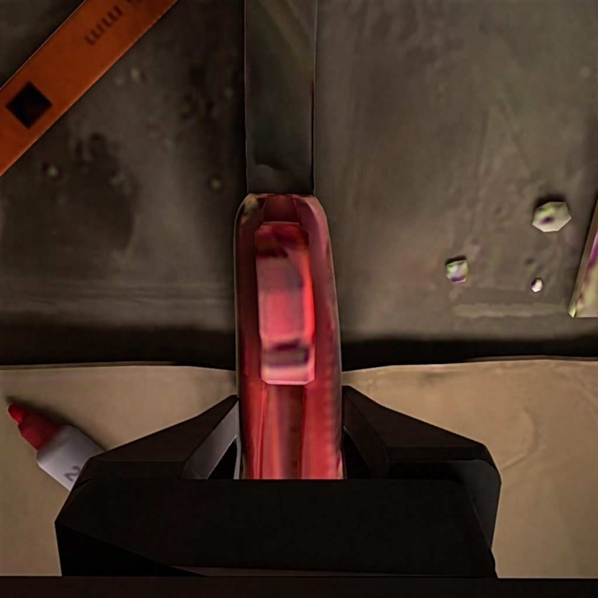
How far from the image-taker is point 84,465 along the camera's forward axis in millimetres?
115

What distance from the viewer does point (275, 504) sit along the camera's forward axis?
105mm

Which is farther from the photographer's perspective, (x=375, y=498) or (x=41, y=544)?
(x=41, y=544)

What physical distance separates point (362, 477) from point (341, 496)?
2.50 inches

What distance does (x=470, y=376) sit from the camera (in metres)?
0.195

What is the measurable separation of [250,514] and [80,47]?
0.125m

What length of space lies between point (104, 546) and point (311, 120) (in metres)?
0.108

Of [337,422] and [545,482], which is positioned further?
[545,482]

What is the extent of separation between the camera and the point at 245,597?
0.279ft

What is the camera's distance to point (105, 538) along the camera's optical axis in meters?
0.099

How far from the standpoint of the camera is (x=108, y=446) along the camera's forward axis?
0.203m

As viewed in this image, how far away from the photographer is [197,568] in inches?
3.73

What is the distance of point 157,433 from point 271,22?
10.0 centimetres

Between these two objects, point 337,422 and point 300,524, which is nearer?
point 300,524

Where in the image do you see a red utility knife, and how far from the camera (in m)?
[267,319], 0.165 m

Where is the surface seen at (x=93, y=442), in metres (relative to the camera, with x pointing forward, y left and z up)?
(0.202, 0.067, -0.047)

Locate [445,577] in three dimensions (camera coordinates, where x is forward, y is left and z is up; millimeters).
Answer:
(88, -21, -40)

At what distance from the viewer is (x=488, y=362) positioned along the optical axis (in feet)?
0.633
